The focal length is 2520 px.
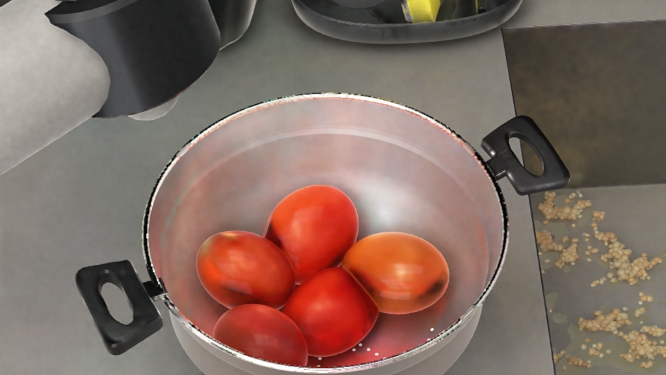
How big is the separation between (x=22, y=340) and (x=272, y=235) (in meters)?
0.20

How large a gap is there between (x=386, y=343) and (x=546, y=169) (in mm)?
166

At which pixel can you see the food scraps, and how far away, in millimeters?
(618, 253), 2078 millimeters

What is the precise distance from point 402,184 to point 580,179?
379 mm

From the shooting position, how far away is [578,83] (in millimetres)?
2031

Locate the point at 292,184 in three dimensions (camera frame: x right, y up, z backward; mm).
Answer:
(-29, 2, -1787)

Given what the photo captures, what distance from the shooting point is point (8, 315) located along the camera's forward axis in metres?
1.80

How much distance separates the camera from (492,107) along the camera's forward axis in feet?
6.31

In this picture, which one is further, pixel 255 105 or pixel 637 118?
pixel 637 118

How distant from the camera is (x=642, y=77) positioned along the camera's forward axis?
6.664ft

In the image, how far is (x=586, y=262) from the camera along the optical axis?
2076 mm

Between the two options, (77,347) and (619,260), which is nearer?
(77,347)

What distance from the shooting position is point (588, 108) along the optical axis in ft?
6.74

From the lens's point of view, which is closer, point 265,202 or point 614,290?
point 265,202

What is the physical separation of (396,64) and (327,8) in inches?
3.14

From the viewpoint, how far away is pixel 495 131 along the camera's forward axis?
67.75 inches

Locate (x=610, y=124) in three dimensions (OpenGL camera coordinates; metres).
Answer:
(0.228, 0.051, -2.070)

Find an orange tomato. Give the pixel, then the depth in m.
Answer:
(400, 269), 1.715 m

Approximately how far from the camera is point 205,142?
1726 millimetres
